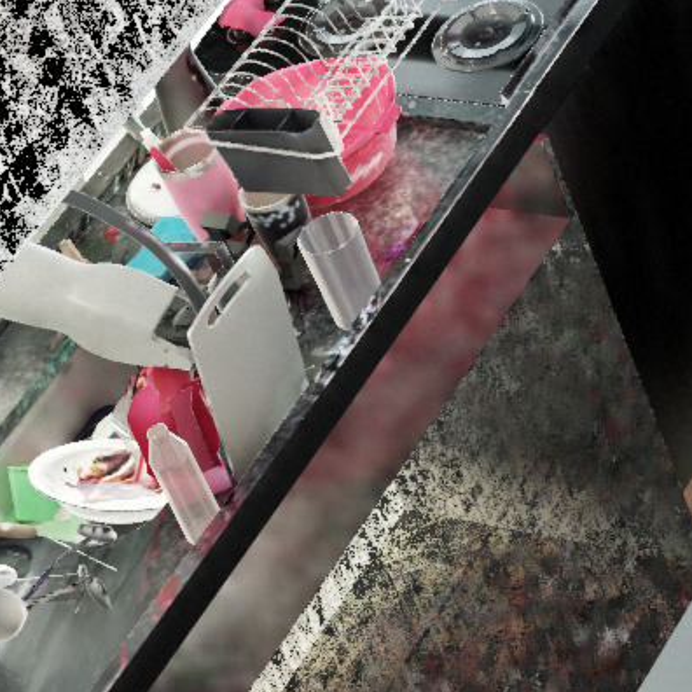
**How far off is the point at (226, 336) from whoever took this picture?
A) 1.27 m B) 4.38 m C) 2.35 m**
B) 4.38 m

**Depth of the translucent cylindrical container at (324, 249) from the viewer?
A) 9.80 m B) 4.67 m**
B) 4.67 m

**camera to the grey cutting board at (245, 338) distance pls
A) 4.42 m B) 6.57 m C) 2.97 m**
A) 4.42 m

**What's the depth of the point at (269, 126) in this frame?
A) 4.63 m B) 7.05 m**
A) 4.63 m

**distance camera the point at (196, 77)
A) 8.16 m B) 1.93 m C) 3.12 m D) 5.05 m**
D) 5.05 m

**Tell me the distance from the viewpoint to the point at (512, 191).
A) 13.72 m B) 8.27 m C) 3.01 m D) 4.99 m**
D) 4.99 m

